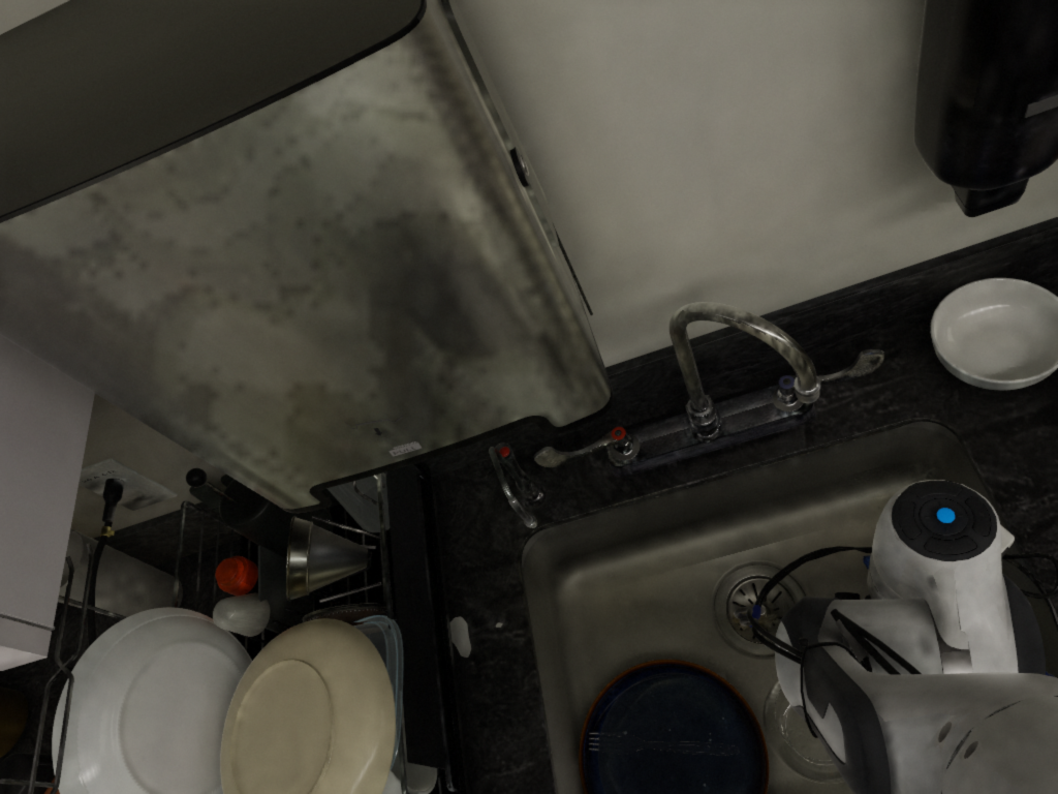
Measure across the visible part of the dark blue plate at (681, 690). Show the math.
Real span ≈ 21.0 cm
Edge pixels: (582, 726), (760, 726)
Span in the image = 760 - 582 = 178 px
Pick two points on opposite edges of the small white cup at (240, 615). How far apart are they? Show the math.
Real span ≈ 5.9 cm
Edge pixels: (212, 615), (269, 615)
Span in the image = 269 - 212 = 57 px
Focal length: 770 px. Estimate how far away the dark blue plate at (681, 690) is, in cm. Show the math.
Depth = focal length × real span / span in the image = 770 × 21.0 / 178 = 90.8 cm
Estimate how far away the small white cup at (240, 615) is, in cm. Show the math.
Depth = focal length × real span / span in the image = 770 × 5.9 / 57 = 79.7 cm
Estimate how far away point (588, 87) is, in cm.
60.2
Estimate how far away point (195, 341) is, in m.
0.474
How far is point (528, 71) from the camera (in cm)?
58.2
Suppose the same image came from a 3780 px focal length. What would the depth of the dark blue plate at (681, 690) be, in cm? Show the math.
Depth = focal length × real span / span in the image = 3780 × 21.0 / 178 = 446.0 cm
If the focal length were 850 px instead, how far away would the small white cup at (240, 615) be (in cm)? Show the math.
Depth = focal length × real span / span in the image = 850 × 5.9 / 57 = 88.0 cm
